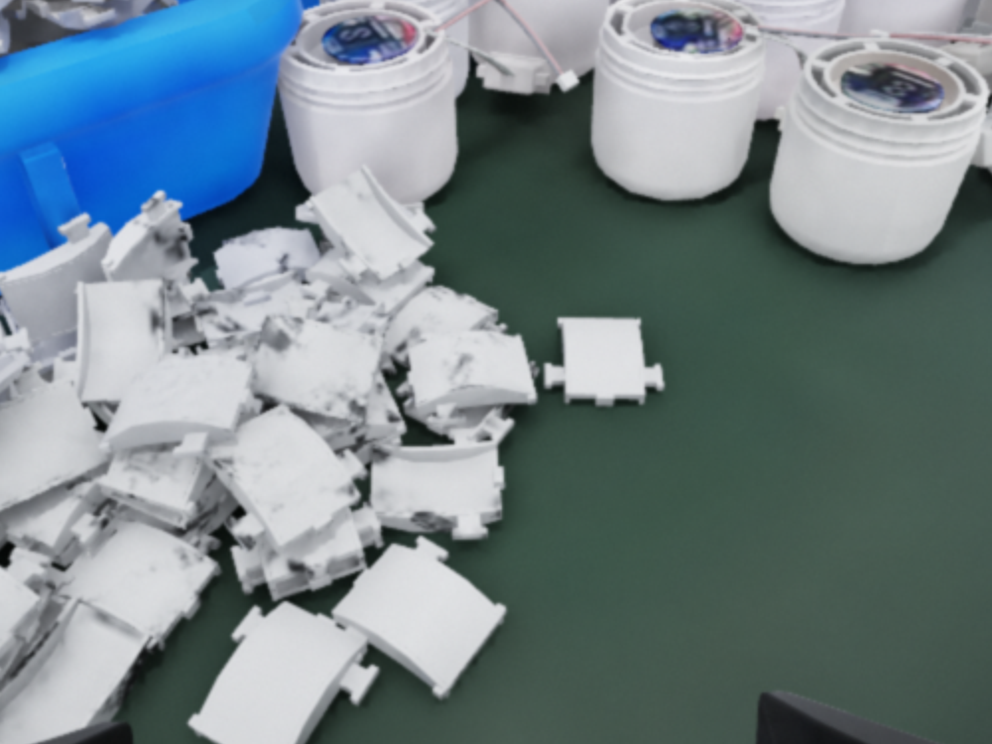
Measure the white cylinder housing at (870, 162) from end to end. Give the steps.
True size ~ 7.0 cm
Opposite edges: (841, 261), (907, 41)
Apparent size = sqrt((907 - 841)**2 + (261 - 41)**2) = 230 px
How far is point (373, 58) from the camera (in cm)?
27.0
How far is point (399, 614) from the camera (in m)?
0.189
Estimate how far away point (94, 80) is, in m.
0.225
